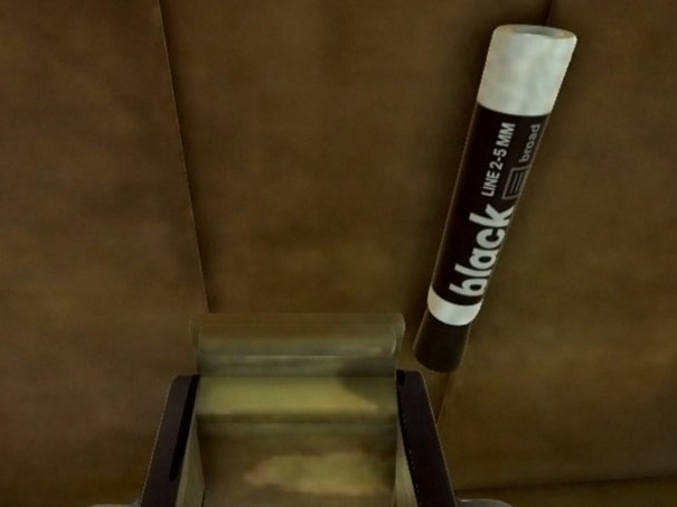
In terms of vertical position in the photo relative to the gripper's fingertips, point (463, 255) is further up.
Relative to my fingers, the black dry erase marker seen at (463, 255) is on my right.
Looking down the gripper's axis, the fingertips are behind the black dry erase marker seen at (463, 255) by 4.3 cm.
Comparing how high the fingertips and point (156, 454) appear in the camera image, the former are higher.
